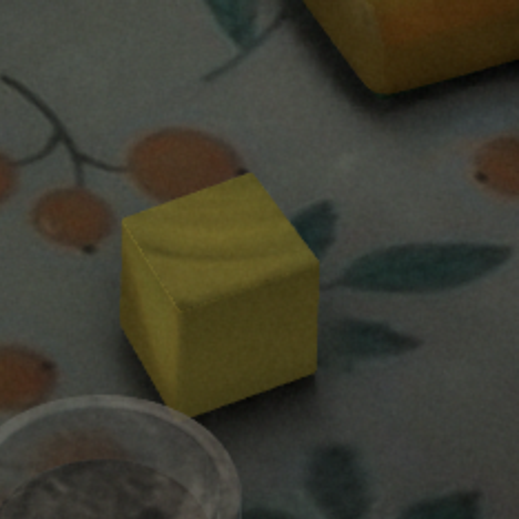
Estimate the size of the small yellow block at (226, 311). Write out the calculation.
Physical size ≈ 4.7 cm
Opposite edges: (184, 195), (256, 394)
Size in the image = √((256 − 184)² + (394 − 195)²) = 212 px
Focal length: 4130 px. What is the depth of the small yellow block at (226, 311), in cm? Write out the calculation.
Depth = focal length × physical size / size in the image = 4130 × 4.7 / 212 = 91.6 cm
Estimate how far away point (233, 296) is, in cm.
89.5
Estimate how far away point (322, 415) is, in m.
0.918
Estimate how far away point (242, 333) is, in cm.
90.5
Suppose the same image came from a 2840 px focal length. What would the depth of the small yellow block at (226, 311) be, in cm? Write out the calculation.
Depth = focal length × physical size / size in the image = 2840 × 4.7 / 212 = 63.0 cm
